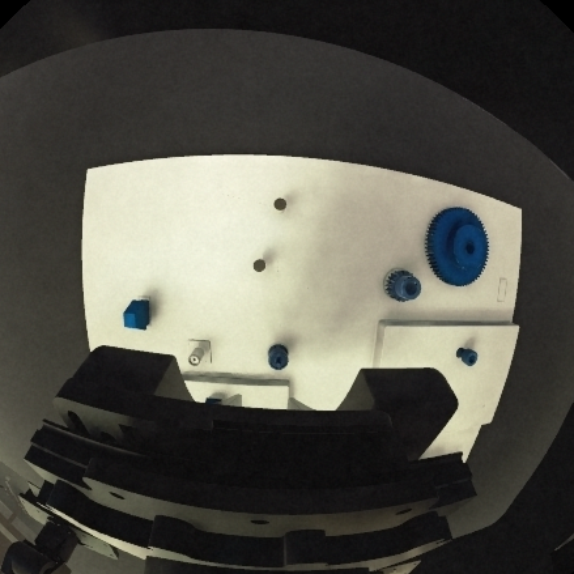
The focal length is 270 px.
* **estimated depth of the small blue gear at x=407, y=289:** 0.18 metres
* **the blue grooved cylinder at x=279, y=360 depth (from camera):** 0.17 metres
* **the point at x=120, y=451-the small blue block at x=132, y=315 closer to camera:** the point at x=120, y=451
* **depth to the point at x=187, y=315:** 0.18 metres
